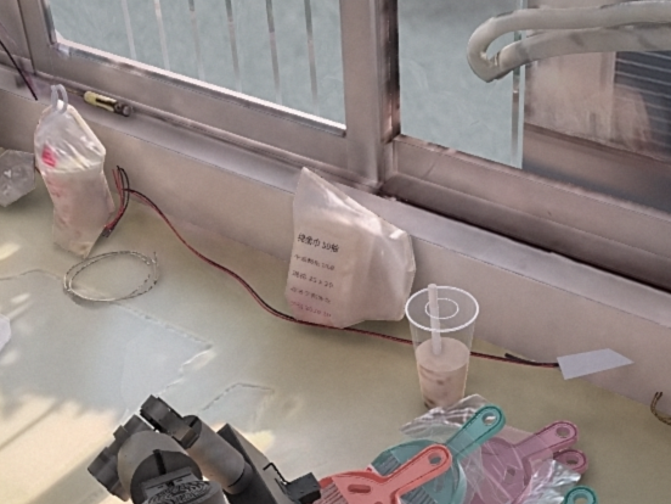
* **the milk tea cup at column 456, row 313 depth from viewpoint:** 1.43m
* **estimated depth of the whitish bag at column 361, row 264:** 1.61m
* **point column 385, row 503 depth (from camera):** 1.31m
* **more remote of point column 18, row 171 and point column 333, row 292:** Point column 18, row 171
